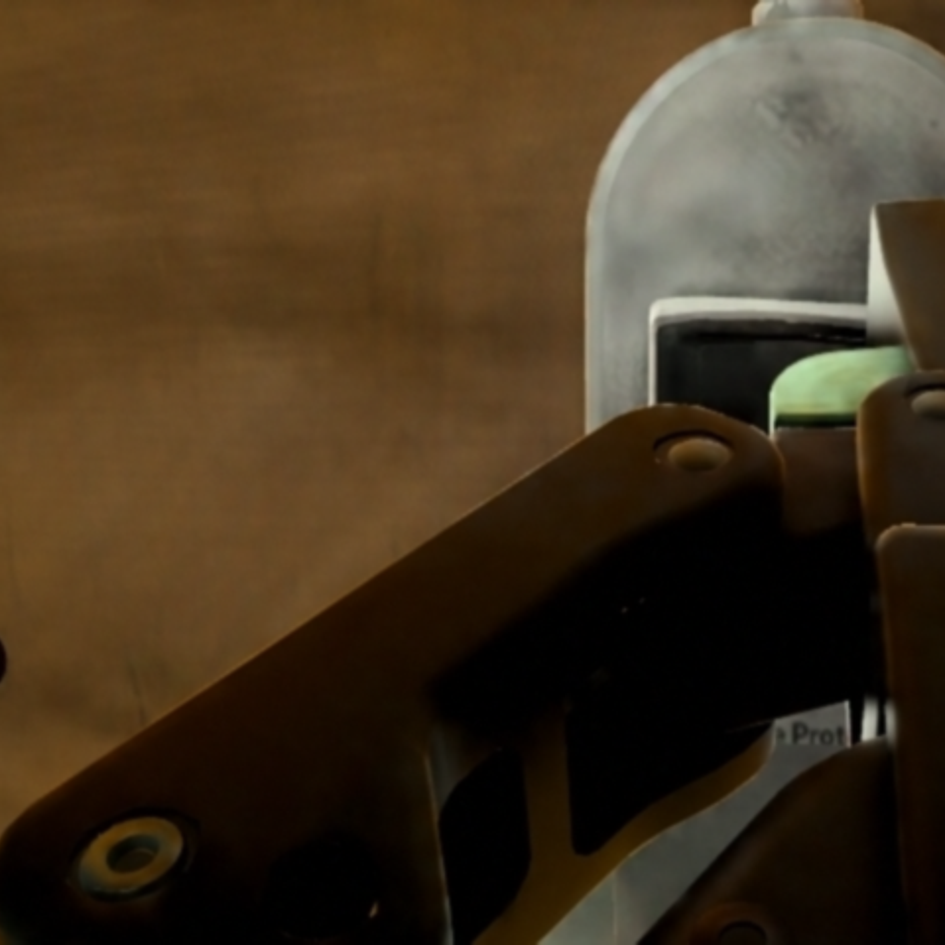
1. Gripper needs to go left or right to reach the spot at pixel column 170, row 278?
left
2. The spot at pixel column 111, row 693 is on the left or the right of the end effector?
left
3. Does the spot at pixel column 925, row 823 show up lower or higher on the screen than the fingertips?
lower
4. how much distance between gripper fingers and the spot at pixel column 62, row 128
4.9 inches
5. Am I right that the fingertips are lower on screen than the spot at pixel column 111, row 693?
no
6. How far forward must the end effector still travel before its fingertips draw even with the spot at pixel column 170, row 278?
2.1 inches
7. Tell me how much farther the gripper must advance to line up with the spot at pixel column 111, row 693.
1.2 inches
